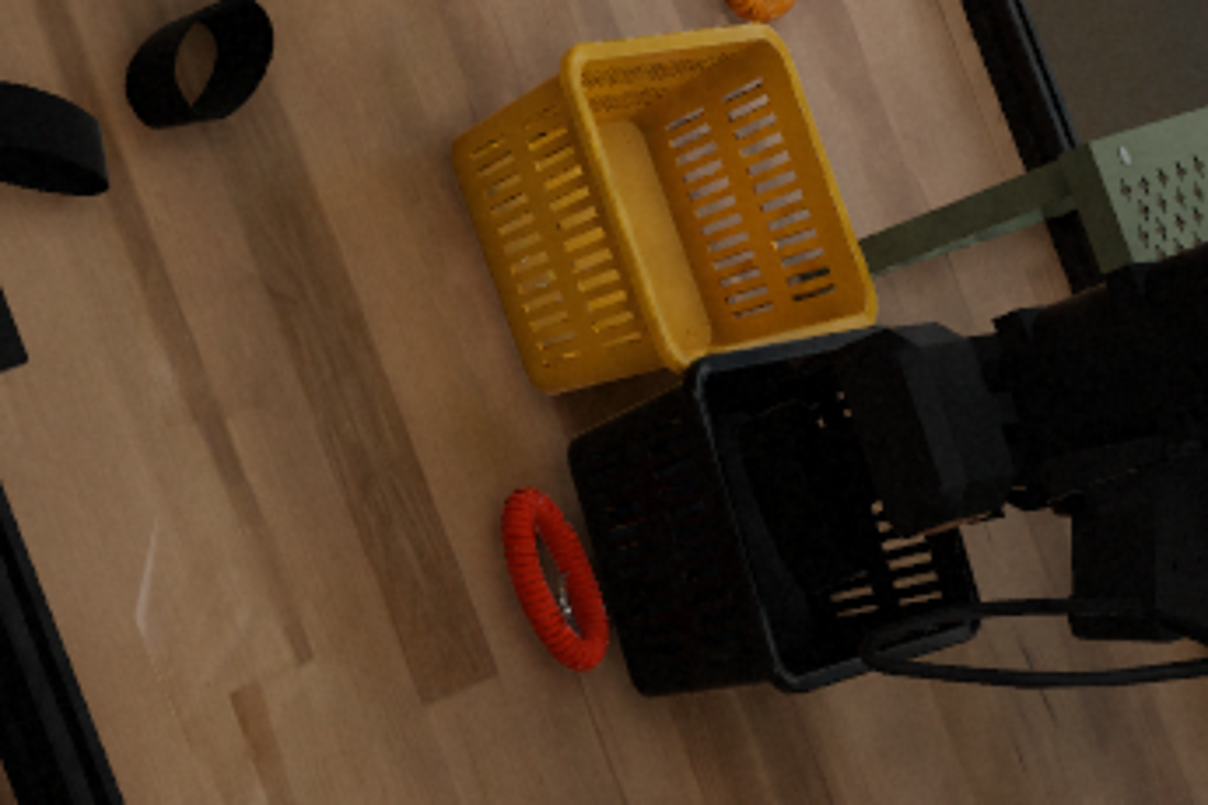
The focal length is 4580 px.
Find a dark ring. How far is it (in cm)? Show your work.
Position in the image: (250, 40)
Endpoints: (181, 17), (224, 118)
Size in the image = sqrt((224 - 181)^2 + (118 - 17)^2) = 110 px
Physical size ≈ 3.4 cm
Depth = focal length * physical size / size in the image = 4580 * 3.4 / 110 = 141.6 cm
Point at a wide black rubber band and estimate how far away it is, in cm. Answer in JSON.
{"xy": [15, 117], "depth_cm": 128.7}
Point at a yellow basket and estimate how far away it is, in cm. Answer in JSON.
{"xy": [621, 306], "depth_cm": 148.2}
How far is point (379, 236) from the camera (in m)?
1.465
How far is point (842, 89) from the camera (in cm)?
177.0
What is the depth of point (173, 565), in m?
1.320
